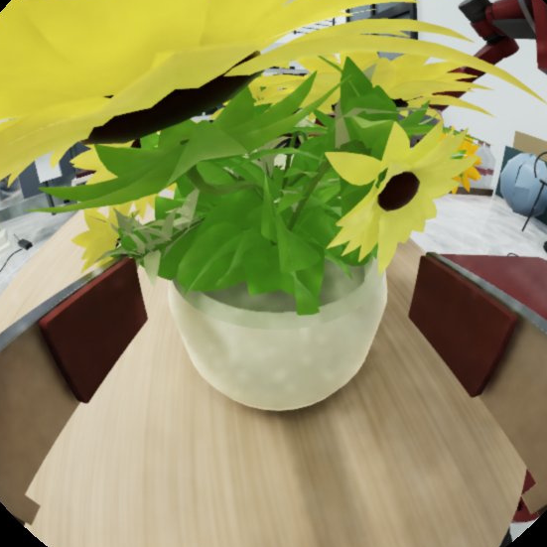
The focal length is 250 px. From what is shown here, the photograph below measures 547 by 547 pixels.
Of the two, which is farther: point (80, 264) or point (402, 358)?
point (80, 264)

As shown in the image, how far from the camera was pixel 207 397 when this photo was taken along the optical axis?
5.12 inches

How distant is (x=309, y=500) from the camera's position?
8.3cm

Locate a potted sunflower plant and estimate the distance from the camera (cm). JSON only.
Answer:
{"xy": [306, 286], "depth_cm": 9.3}

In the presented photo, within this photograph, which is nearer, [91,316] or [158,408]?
[91,316]

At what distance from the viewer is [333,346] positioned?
8.8 centimetres

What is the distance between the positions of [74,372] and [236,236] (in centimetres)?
6.5

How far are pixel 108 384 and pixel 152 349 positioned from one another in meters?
0.04

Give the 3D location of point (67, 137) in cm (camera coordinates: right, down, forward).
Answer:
(-2.5, -1.6, 2.0)

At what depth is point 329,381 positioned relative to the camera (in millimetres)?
102

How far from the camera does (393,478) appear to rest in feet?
0.28

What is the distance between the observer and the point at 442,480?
7.8 cm

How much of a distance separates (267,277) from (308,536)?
119 mm

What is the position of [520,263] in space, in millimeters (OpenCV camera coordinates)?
(647, -12, 443)

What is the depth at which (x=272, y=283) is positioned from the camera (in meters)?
0.09

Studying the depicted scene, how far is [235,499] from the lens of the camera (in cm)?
8.4

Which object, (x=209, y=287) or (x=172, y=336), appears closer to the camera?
(x=209, y=287)

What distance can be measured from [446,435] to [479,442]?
25 mm
